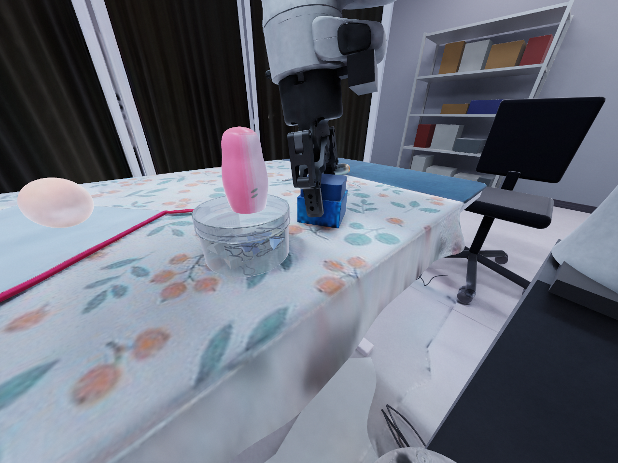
Along the viewing direction, how far away is the office chair at pixel x=529, y=153? Use centimetres. Just the number. -> 130.3
Tell me the distance from the viewpoint to the clear round tub at pixel x=253, y=260. Use centimetres. Just the number. -> 19.9
Tell me how far into the scene pixel x=467, y=386 sits, measured from the camera. Use centimetres. Just the number. -> 30.9
If I'm looking through this camera, how far away is pixel x=162, y=14? Use centimetres. Just the number. -> 66.2
